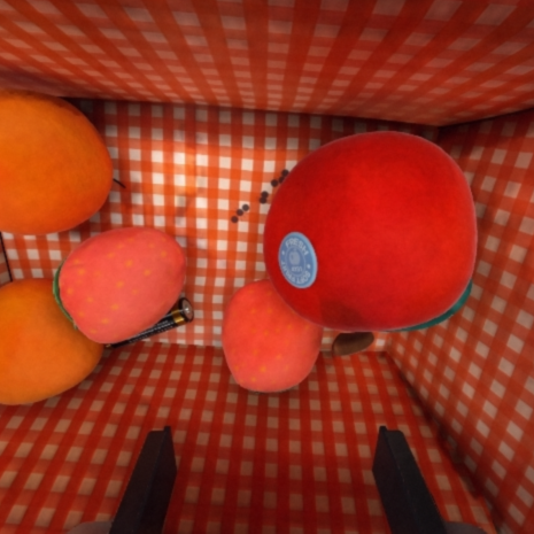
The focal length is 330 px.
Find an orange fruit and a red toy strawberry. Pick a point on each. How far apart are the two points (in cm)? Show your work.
Orange fruit: pixel (37, 188), depth ≈ 11.7 cm
Red toy strawberry: pixel (126, 288), depth ≈ 13.3 cm
Difference across the image ≈ 4.4 cm
Depth difference = 13.3 - 11.7 = 1.6 cm
Total distance = √(difference across the image² + depth difference²) = √(4.4² + 1.6²) = 4.7 cm
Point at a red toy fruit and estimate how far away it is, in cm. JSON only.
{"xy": [379, 201], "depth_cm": 9.9}
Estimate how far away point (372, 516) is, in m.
0.132
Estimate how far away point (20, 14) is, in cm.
7.8
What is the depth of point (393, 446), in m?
0.100
